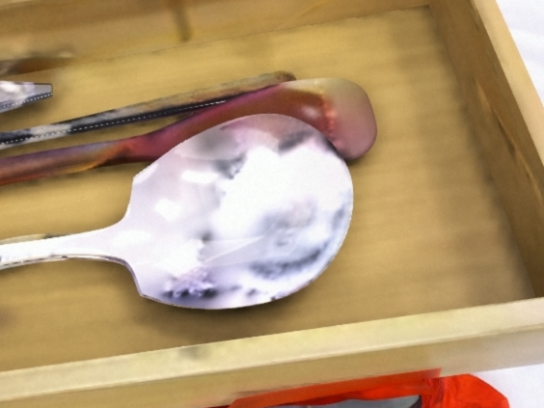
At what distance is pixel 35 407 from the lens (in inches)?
6.45

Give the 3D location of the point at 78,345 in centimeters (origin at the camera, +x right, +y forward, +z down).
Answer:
(-6.3, 19.6, 4.6)

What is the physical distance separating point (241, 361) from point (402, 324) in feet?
0.14

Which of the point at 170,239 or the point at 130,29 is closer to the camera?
the point at 170,239

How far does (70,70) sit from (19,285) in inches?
3.83

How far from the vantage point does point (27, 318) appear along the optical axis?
0.20 metres

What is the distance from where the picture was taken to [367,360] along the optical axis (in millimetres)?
160

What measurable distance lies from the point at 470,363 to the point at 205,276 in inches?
3.22

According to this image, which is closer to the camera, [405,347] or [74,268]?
[405,347]

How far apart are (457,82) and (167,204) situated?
119 mm

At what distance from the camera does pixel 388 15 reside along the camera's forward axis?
25.3cm

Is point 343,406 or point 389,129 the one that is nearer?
point 389,129

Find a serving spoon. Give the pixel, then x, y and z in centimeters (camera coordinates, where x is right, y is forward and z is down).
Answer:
(251, 237), at (-0.7, 19.6, 1.1)

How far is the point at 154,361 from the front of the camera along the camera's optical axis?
154 mm

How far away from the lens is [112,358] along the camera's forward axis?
15.5cm

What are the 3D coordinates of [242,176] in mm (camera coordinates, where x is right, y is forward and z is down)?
(-10, 201, -9)

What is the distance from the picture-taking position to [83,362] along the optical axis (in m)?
0.15

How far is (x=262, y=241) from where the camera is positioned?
7.61 inches
